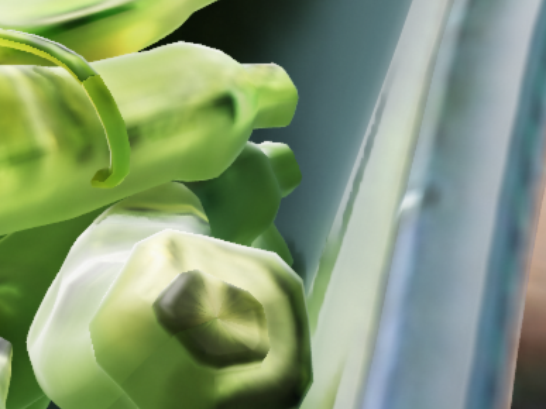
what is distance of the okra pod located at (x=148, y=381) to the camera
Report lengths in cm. 49.0
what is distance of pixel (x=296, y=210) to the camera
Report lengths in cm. 63.6
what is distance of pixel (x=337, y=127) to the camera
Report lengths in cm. 63.0
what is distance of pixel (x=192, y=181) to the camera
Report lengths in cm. 59.9
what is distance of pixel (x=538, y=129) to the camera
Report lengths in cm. 50.0
